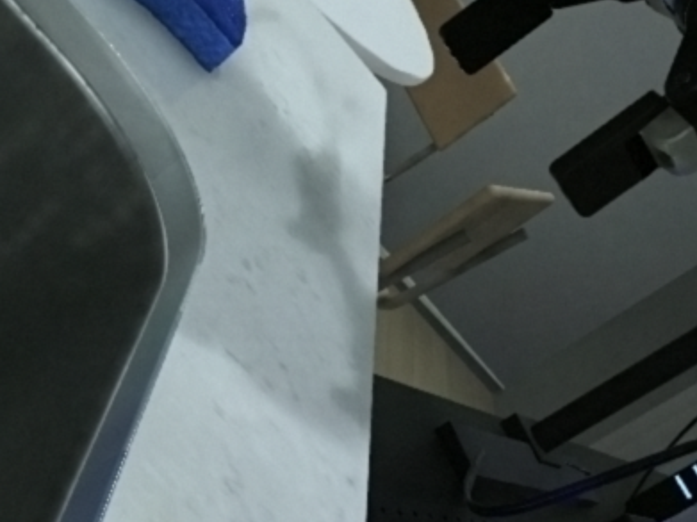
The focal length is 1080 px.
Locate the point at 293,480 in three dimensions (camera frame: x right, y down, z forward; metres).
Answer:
(-0.017, 0.069, 0.337)

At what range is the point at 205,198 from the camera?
1.346ft

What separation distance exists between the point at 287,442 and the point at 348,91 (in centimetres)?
38.4

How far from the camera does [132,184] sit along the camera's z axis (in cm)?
42.2

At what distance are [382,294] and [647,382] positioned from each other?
96.8 cm

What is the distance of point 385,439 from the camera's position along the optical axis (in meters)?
0.90

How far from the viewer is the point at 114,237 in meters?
0.42

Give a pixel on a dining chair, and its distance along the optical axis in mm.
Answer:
[446, 248], 1603 mm

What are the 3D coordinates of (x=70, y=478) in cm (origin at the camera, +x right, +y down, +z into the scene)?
(-7.4, 5.8, 28.1)

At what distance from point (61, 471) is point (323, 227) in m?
0.24

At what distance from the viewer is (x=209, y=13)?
0.48 metres

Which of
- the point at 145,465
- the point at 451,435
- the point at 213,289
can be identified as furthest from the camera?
the point at 451,435

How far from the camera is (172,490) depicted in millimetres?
280

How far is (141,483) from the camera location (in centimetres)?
27.2

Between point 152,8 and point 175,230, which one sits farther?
point 152,8

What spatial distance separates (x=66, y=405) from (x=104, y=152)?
135 mm

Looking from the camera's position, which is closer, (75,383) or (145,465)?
(145,465)

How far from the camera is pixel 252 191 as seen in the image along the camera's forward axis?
17.87 inches
